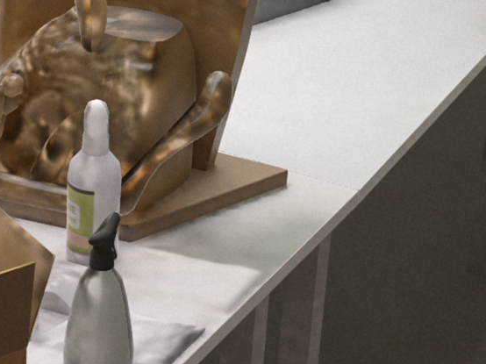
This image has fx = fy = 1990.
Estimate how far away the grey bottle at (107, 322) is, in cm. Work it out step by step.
Actual size ≈ 7.5 cm
Opposite edges: (67, 322), (131, 322)
Apparent size = 131 - 67 = 64 px
Depth = focal length · actual size / apparent size = 1990 · 7.5 / 64 = 233.2 cm
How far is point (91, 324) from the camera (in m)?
2.32
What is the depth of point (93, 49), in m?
2.66
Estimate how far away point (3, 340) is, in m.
2.03
